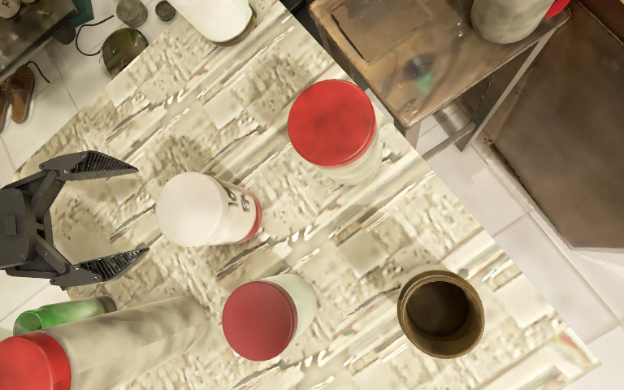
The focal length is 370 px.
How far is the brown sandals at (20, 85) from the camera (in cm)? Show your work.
Physical size ≈ 28.2 cm
Endpoints: (16, 122), (23, 65)
Size in pixels = √((23 - 16)² + (122 - 65)²) = 57 px
Depth = focal length × physical size / size in pixels = 370 × 28.2 / 57 = 183.1 cm
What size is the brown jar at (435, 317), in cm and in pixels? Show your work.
Physical size ≈ 8.5 cm
Endpoints: (417, 348), (461, 277)
Size in pixels = √((461 - 417)² + (348 - 277)²) = 84 px
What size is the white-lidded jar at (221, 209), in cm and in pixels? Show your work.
Physical size ≈ 15.3 cm
Endpoints: (155, 209), (261, 209)
Size in pixels = 261 - 155 = 106 px
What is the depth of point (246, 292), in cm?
43.7
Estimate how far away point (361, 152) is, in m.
0.38
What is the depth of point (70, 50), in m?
1.73
